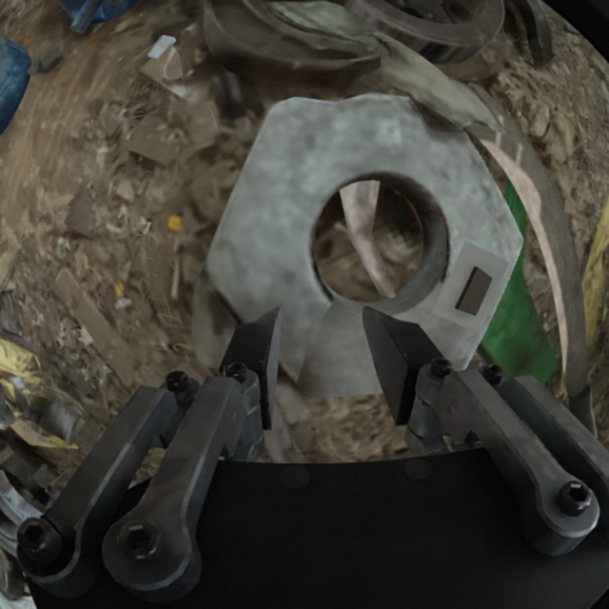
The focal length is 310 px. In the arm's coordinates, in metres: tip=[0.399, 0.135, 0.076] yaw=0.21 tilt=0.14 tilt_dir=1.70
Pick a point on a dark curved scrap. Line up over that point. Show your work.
Dark curved scrap: pixel (297, 63)
Going straight down, the gripper lands at: (318, 302)
Gap right in the picture ≈ -0.010 m
Gap up in the picture ≈ 0.131 m
Picture right, in the arm's axes = (cos(yaw), sin(yaw)) = (cos(0.21), sin(0.21)) = (0.978, 0.208)
Picture up, in the arm's axes = (-sin(yaw), cos(yaw)) = (-0.208, 0.978)
Move = gap right × picture right + gap up × picture up = -0.010 × (0.978, 0.208) + 0.131 × (-0.208, 0.978) = (-0.037, 0.126) m
New position = tip + move = (0.399, 0.135) + (-0.037, 0.126) = (0.362, 0.261) m
Length of the move = √((-0.037)² + 0.126²) = 0.131 m
Lined up before the move (within 0.02 m)? 0.131 ≥ 0.02, so no
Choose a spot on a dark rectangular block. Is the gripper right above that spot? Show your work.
Dark rectangular block: pixel (471, 297)
Going straight down, the gripper lands at: (318, 302)
Gap right in the picture ≈ 0.083 m
Gap up in the picture ≈ 0.003 m
Picture right, in the arm's axes = (cos(yaw), sin(yaw)) = (cos(0.21), sin(0.21)) = (0.978, 0.208)
Picture up, in the arm's axes = (-sin(yaw), cos(yaw)) = (-0.208, 0.978)
Move = gap right × picture right + gap up × picture up = 0.083 × (0.978, 0.208) + 0.003 × (-0.208, 0.978) = (0.081, 0.020) m
New position = tip + move = (0.399, 0.135) + (0.081, 0.020) = (0.480, 0.155) m
Length of the move = √(0.081² + 0.020²) = 0.083 m
Lined up (within 0.02 m)? 0.083 ≥ 0.02, so no
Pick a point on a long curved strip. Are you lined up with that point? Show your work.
Long curved strip: pixel (531, 194)
Going straight down, the gripper lands at: (318, 302)
Gap right in the picture ≈ 0.152 m
Gap up in the picture ≈ 0.070 m
Picture right, in the arm's axes = (cos(yaw), sin(yaw)) = (cos(0.21), sin(0.21)) = (0.978, 0.208)
Picture up, in the arm's axes = (-sin(yaw), cos(yaw)) = (-0.208, 0.978)
Move = gap right × picture right + gap up × picture up = 0.152 × (0.978, 0.208) + 0.070 × (-0.208, 0.978) = (0.134, 0.100) m
New position = tip + move = (0.399, 0.135) + (0.134, 0.100) = (0.533, 0.235) m
Length of the move = √(0.134² + 0.100²) = 0.167 m
Lined up (within 0.02 m)? 0.167 ≥ 0.02, so no
